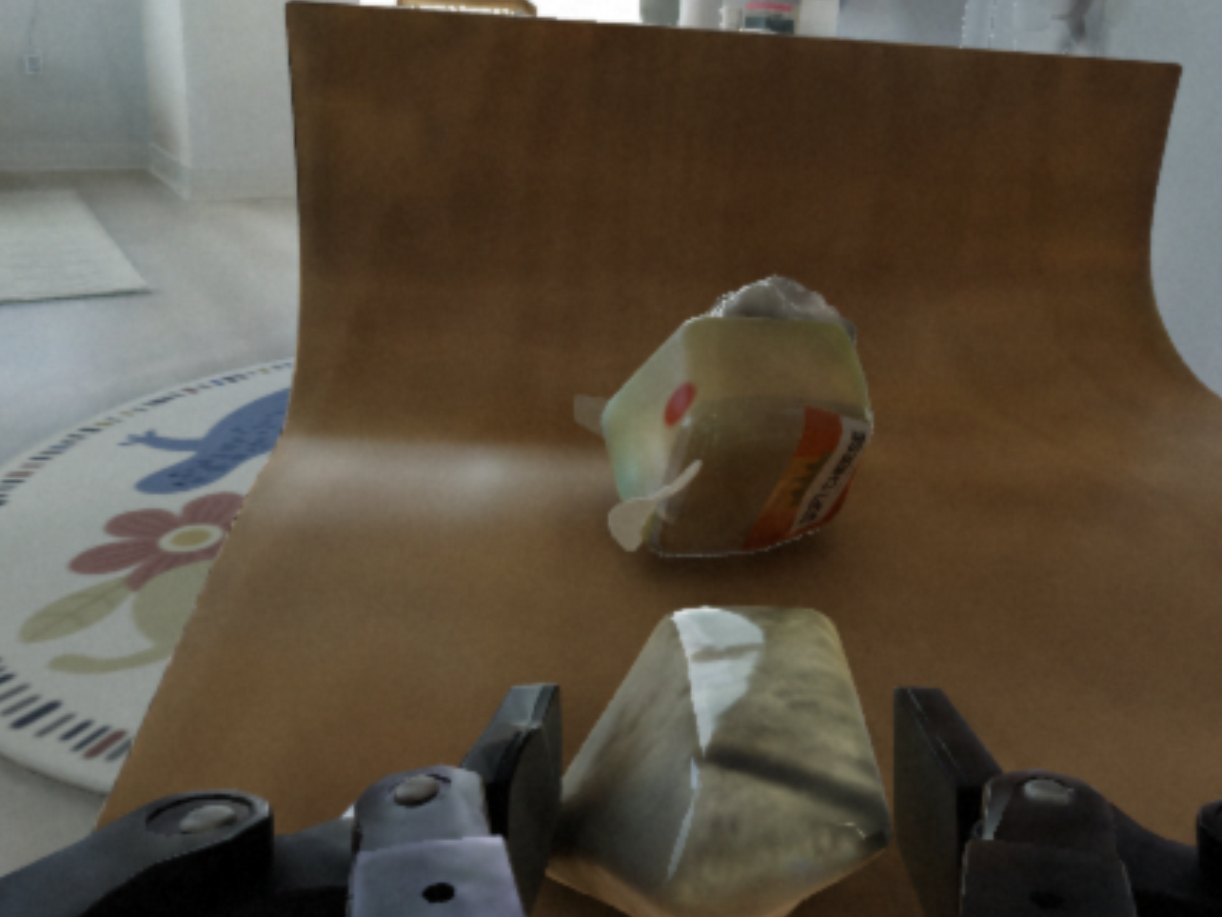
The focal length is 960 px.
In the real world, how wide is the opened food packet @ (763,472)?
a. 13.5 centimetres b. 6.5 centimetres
b

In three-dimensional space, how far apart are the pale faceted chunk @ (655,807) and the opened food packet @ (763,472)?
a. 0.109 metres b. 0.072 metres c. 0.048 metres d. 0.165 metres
a

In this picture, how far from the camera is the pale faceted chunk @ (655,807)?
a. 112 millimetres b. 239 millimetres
a

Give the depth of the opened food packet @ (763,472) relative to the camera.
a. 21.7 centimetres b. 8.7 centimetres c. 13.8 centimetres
a

